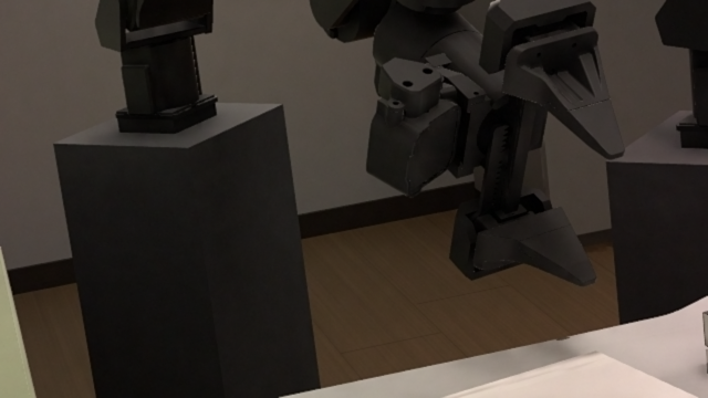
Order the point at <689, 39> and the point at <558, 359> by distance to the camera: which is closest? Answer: The point at <558, 359>
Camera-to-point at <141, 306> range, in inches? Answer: 61.0 inches
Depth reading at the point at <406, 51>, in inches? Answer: 43.7 inches
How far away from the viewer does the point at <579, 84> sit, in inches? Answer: 40.1 inches
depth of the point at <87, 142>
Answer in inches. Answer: 60.4 inches
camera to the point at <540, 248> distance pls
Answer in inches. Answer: 42.1 inches
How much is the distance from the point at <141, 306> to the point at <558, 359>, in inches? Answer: 22.0 inches
